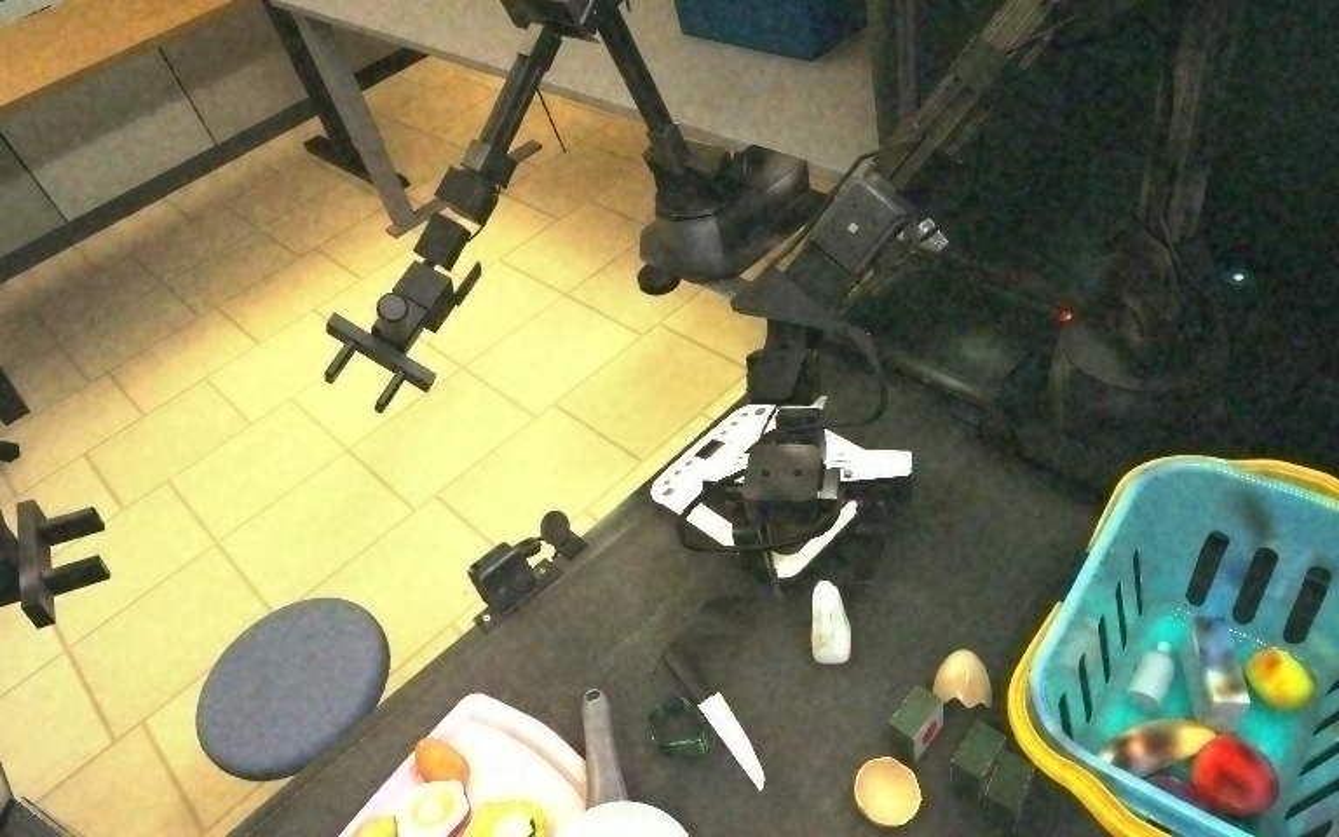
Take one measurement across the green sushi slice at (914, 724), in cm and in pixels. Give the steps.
True size ≈ 4.9 cm
Opposite edges: (896, 750), (936, 696)
Size in the image = √((936 − 896)² + (750 − 696)²) = 67 px
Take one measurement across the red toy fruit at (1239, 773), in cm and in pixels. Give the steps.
True size ≈ 4.4 cm
Opposite edges: (1214, 805), (1259, 749)
Size in the image = √((1259 − 1214)² + (805 − 749)²) = 72 px
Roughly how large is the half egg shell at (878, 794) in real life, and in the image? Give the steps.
True size ≈ 4.3 cm
Opposite edges: (856, 802), (916, 782)
Size in the image = √((916 − 856)² + (802 − 782)²) = 63 px
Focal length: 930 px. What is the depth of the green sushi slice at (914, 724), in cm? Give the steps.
Depth = focal length × true size / size in the image = 930 × 4.9 / 67 = 68.0 cm
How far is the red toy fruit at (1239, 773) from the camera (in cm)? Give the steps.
Depth = focal length × true size / size in the image = 930 × 4.4 / 72 = 56.8 cm
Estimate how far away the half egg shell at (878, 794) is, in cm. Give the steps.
Depth = focal length × true size / size in the image = 930 × 4.3 / 63 = 63.5 cm
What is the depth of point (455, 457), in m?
2.107
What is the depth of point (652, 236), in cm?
114.9
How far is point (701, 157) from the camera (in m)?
1.013
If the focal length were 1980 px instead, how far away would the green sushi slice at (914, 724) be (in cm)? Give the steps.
Depth = focal length × true size / size in the image = 1980 × 4.9 / 67 = 144.8 cm
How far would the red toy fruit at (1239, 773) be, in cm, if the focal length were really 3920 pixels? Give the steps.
Depth = focal length × true size / size in the image = 3920 × 4.4 / 72 = 239.6 cm
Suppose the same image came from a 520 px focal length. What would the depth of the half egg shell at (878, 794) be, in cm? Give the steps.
Depth = focal length × true size / size in the image = 520 × 4.3 / 63 = 35.5 cm
